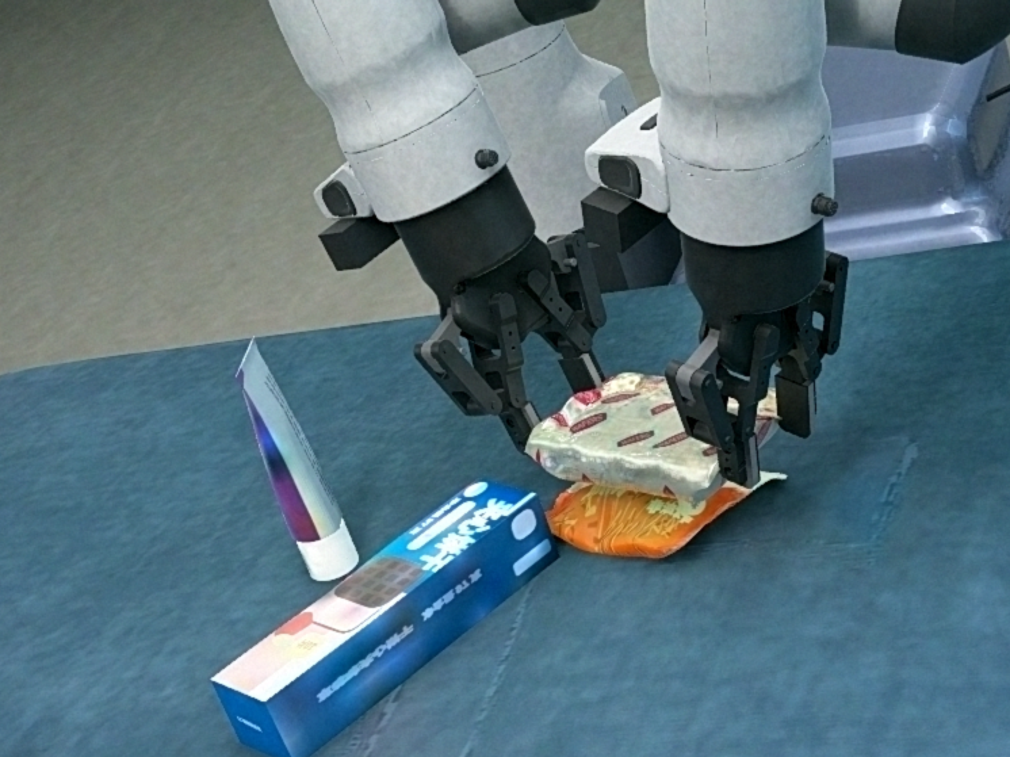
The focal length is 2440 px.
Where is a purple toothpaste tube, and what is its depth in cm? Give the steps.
Pixel: (280, 434)
Edges: (244, 356), (322, 538)
Apparent size = √((322 − 244)² + (538 − 356)²) = 198 px
True size ≈ 12.6 cm
Depth = focal length × true size ÷ apparent size = 2440 × 12.6 ÷ 198 = 155.3 cm
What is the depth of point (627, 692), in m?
1.326
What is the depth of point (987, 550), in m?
1.330
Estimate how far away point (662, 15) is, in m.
1.171
